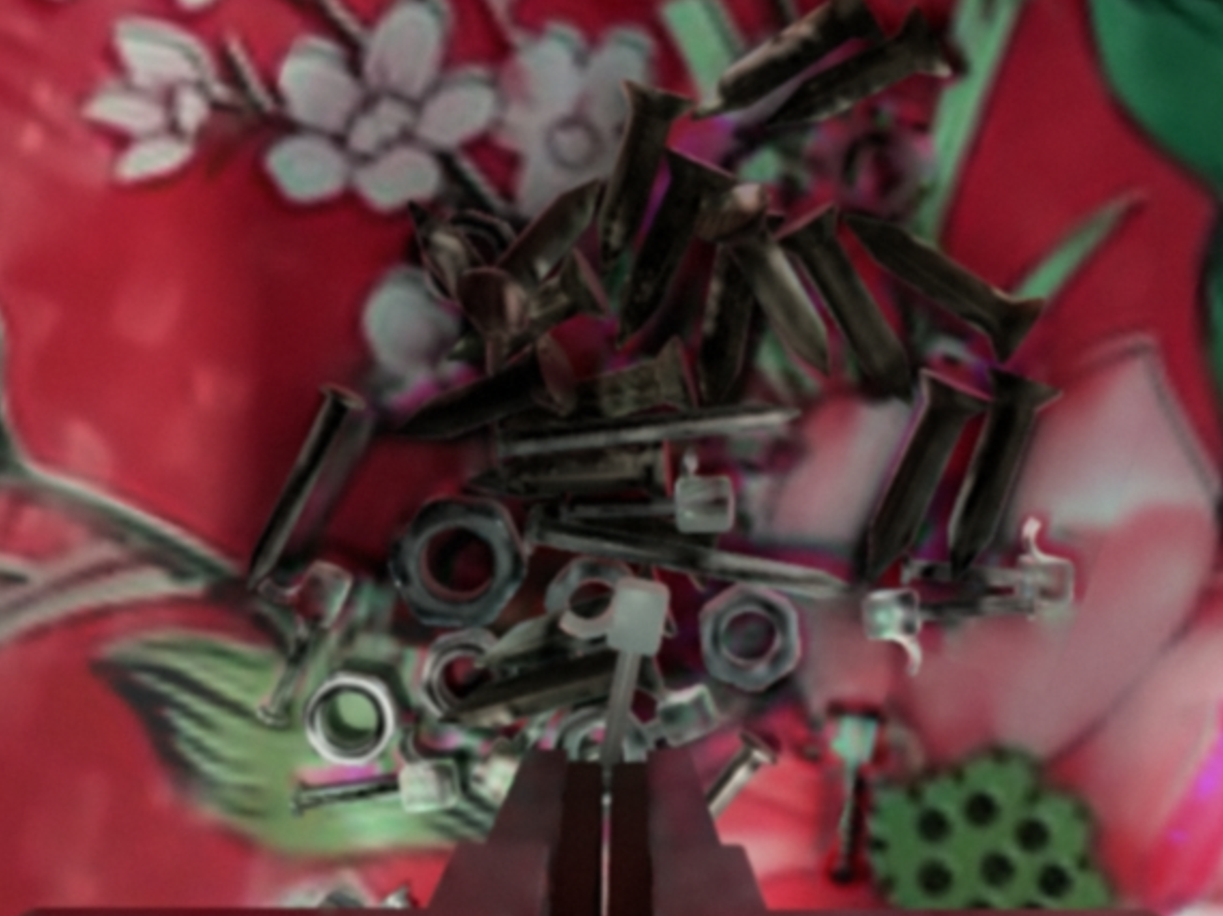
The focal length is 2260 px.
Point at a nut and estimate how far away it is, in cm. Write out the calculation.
Location: (410, 556)
Edges: (417, 617), (500, 504)
Size in the image = sqrt((500 - 417)^2 + (617 - 504)^2) = 140 px
True size ≈ 1.4 cm
Distance = focal length * true size / size in the image = 2260 * 1.4 / 140 = 22.6 cm
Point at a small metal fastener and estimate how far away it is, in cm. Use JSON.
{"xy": [312, 593], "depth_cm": 23.0}
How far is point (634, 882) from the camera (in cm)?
15.7
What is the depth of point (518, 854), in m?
0.144
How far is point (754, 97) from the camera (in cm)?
22.8
